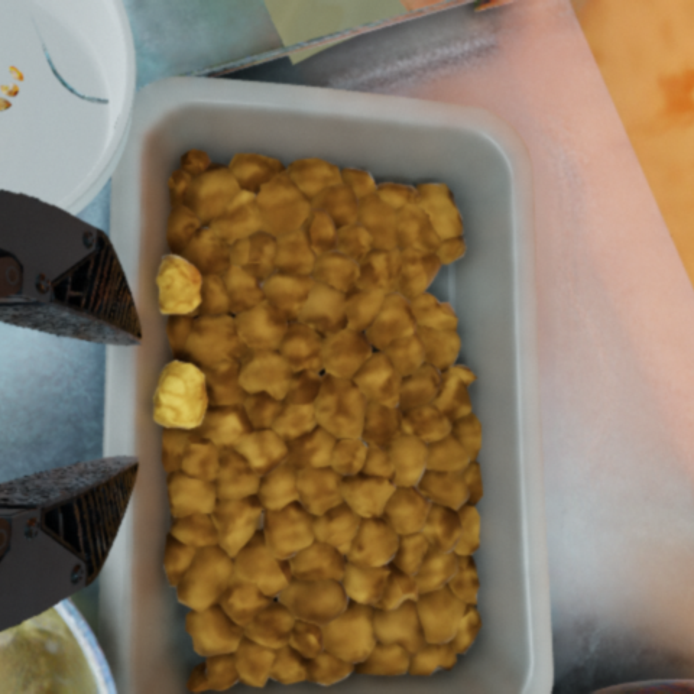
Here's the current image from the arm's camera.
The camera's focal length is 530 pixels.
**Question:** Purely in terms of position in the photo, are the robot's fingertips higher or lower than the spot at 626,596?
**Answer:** Higher.

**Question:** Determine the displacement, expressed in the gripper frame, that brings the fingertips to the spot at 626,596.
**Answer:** Right 0.234 meters, then down 0.116 meters, then forward 0.151 meters.

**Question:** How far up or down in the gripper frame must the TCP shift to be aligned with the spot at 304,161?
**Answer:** Up 0.125 meters.

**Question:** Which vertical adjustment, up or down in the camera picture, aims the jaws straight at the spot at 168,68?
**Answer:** Up.

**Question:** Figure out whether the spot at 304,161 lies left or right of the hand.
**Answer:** Right.

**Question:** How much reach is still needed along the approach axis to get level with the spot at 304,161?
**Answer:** ~0.081 meters.

